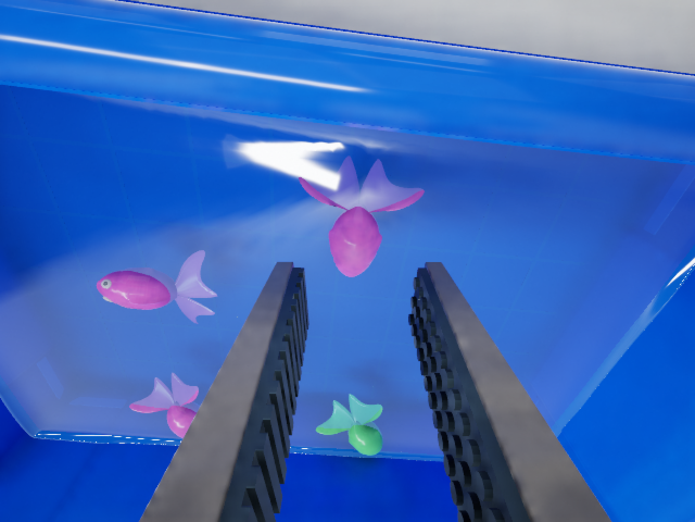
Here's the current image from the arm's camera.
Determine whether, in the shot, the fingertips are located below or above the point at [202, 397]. above
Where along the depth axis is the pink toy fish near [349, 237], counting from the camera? 96 millimetres
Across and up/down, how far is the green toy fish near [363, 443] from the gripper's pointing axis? right: 5 millimetres, down: 109 millimetres
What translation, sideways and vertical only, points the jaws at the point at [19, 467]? left: 164 millimetres, down: 113 millimetres
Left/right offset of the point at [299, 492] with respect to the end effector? left: 27 millimetres
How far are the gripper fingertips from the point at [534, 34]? 105 millimetres
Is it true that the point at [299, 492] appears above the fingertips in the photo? no
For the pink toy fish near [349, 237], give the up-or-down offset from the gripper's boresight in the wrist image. up: 8 millimetres
